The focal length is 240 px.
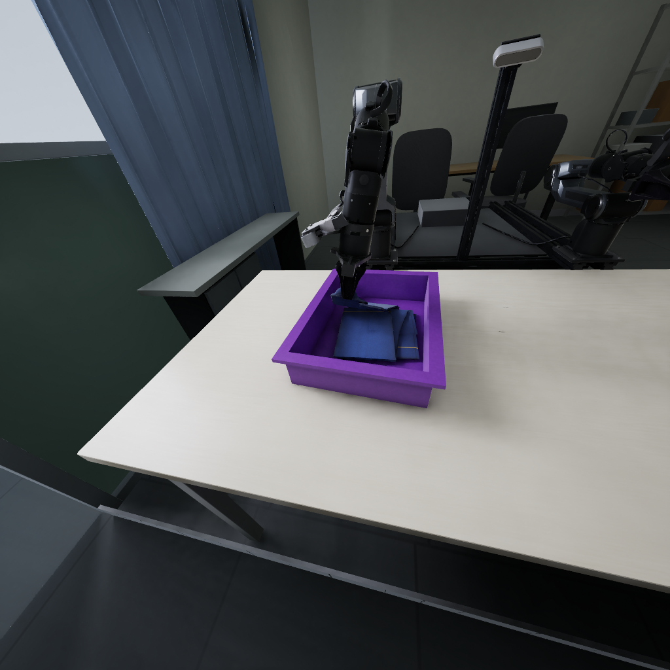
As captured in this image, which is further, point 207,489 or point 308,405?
point 207,489

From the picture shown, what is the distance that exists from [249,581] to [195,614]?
16.8 cm

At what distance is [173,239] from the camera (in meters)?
1.138

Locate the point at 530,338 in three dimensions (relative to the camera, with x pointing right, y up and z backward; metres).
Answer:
(0.406, -0.007, -0.493)

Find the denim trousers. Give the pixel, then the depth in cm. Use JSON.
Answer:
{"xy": [388, 322], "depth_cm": 53.2}

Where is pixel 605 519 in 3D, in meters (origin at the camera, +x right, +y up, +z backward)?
(0.300, -0.205, -0.264)

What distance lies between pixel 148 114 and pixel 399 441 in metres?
1.482

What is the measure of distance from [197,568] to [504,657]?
3.109 feet

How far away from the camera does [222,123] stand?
133.2 cm

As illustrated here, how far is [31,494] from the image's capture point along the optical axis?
1078 mm

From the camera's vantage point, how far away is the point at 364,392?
1.348 ft

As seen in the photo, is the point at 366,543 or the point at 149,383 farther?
the point at 366,543

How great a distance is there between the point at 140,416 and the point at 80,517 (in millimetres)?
1078

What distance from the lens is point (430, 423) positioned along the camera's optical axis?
37.1 centimetres

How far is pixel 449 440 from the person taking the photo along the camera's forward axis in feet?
1.140

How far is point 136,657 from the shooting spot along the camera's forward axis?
2.269 feet

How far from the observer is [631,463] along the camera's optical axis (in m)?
0.304

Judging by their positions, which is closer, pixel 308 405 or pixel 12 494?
pixel 308 405
